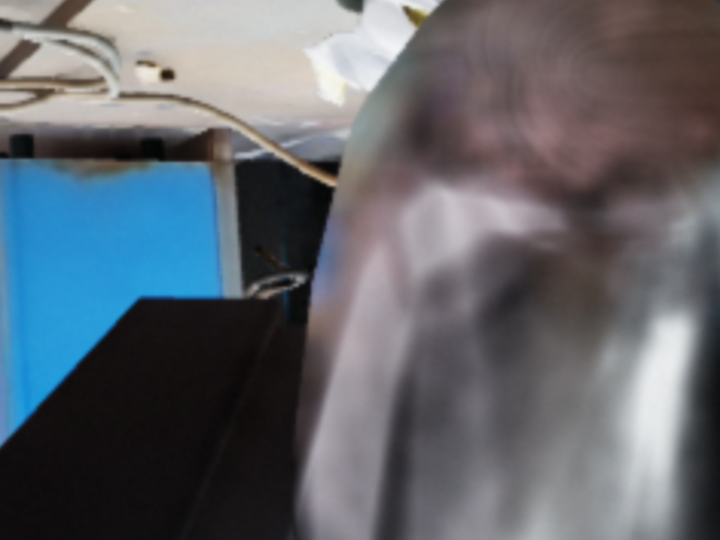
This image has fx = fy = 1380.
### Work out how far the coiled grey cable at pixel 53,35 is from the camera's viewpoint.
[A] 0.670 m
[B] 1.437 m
[A] 0.670 m

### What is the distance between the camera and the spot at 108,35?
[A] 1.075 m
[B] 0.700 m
[B] 0.700 m

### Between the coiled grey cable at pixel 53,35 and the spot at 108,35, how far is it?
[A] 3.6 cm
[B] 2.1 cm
[A] 3.6 cm

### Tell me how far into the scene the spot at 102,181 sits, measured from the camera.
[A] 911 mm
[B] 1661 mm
[A] 911 mm

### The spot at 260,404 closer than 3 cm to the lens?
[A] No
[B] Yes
[A] No

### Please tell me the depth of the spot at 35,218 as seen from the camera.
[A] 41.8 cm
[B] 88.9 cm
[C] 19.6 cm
[B] 88.9 cm

